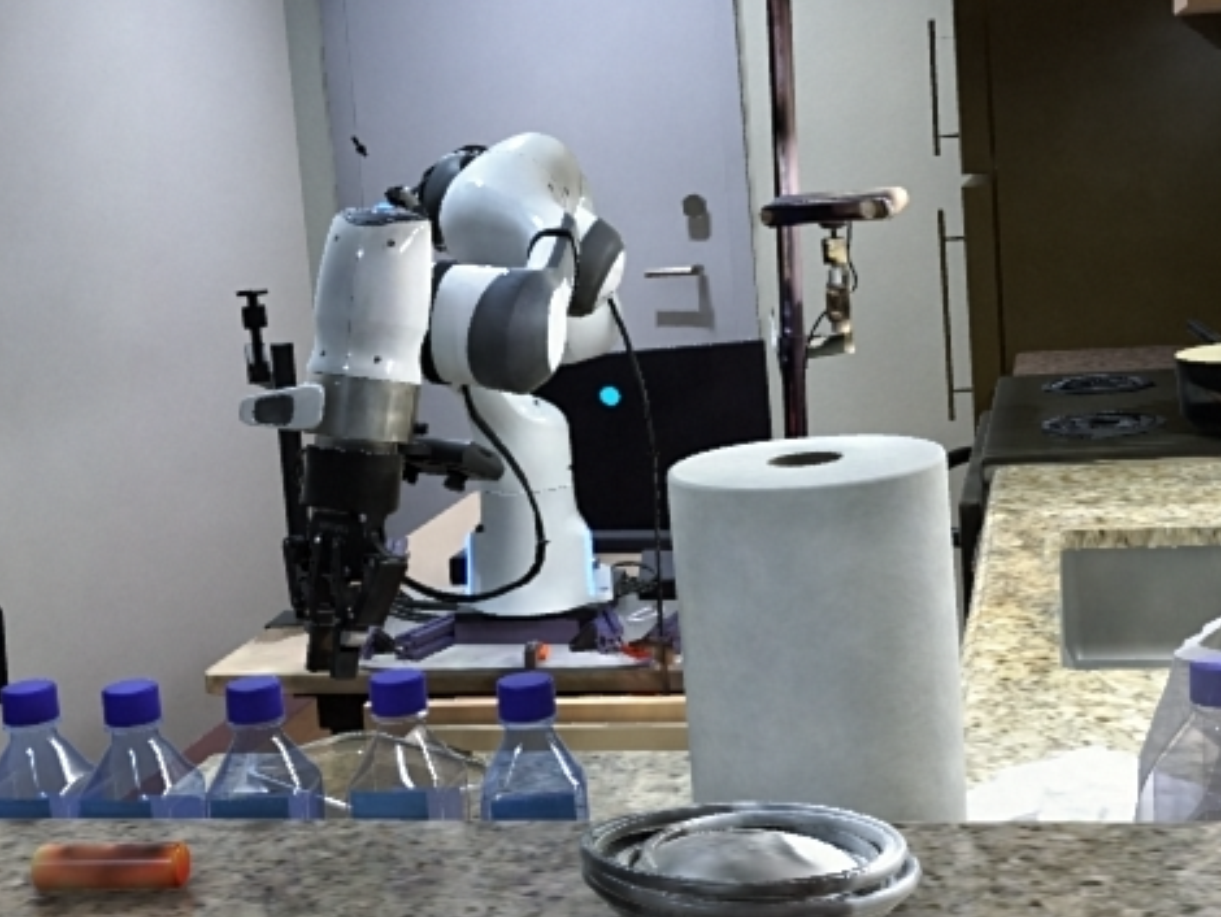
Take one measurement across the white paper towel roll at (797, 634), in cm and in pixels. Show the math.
Physical span ~ 14.4 cm
Endpoints: (680, 642), (958, 624)
Span in pixels = sqrt((958 - 680)**2 + (642 - 624)**2) = 279 px
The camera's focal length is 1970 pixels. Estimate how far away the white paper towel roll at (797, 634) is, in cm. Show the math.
Distance from the camera = focal length * physical span / span in pixels = 1970 * 14.4 / 279 = 101.7 cm
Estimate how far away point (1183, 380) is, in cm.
256.3
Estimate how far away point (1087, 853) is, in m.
0.910
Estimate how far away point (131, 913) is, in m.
0.924
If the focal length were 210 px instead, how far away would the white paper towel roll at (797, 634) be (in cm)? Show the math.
Distance from the camera = focal length * physical span / span in pixels = 210 * 14.4 / 279 = 10.8 cm
